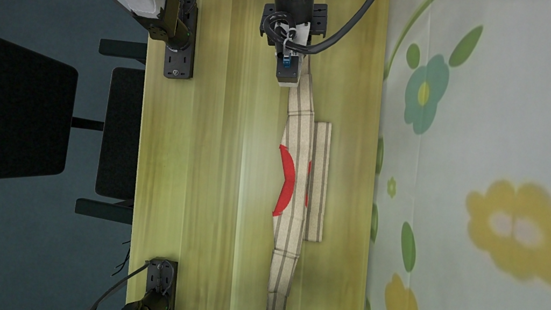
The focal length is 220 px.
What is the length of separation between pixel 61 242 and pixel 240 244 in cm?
161.7

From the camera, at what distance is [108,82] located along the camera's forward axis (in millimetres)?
1421

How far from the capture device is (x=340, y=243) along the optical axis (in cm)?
53.4

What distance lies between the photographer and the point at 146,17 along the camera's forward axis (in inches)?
16.45

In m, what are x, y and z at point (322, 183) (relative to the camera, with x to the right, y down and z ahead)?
(0.110, 0.067, 0.522)

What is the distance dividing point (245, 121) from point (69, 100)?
2.311ft

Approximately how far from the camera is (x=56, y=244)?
145.3 centimetres

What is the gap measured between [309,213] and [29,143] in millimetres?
883

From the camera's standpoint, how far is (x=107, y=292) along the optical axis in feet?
1.509

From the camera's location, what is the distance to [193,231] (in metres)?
0.575

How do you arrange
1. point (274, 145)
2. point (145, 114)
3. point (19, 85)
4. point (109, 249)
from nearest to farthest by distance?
point (274, 145), point (145, 114), point (19, 85), point (109, 249)

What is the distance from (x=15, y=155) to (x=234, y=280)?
75.1 centimetres

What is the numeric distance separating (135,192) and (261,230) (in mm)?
351

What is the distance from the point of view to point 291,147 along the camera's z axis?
48.6 cm

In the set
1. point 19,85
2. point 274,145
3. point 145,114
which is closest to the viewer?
point 274,145

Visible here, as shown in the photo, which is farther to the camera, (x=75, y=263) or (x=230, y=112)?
(x=75, y=263)

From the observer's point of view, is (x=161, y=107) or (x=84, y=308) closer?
(x=161, y=107)

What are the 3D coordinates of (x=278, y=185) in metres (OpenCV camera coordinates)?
(0.007, 0.077, 0.552)

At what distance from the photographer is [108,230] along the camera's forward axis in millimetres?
1413

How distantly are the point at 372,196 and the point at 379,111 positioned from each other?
7.94 inches

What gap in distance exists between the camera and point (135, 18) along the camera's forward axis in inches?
16.64

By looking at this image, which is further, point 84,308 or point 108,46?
point 84,308

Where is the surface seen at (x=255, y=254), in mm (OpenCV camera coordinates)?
(-49, 249, 556)
